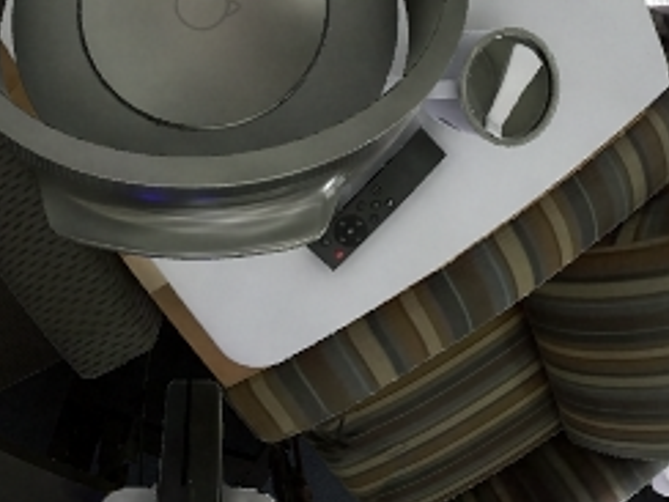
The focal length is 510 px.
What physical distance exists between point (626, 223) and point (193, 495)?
0.694 meters

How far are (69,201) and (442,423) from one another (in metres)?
0.963

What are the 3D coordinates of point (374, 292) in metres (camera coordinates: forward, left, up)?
(0.515, -0.040, -0.042)

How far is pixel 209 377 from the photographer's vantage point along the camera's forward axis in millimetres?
1309

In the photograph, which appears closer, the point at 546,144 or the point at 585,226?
the point at 546,144

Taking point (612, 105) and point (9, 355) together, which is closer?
point (612, 105)

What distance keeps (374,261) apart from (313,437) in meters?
0.526

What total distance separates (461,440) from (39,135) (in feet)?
3.392

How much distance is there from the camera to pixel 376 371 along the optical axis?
0.619 meters

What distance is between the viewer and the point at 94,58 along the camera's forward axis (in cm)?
10.4

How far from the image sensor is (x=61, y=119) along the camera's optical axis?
0.346 feet

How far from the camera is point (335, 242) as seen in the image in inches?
18.50

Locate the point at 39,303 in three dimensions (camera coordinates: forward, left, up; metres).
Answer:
(0.506, 0.327, -0.070)

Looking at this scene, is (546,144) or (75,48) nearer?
(75,48)

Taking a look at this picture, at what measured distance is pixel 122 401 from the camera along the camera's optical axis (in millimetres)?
1294

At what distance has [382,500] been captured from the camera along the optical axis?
1.008m

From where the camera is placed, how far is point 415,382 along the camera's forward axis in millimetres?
881

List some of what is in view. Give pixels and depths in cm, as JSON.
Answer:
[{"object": "gray coffee maker", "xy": [253, 69], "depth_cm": 11.3}, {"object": "black remote control", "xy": [409, 160], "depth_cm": 45.6}]
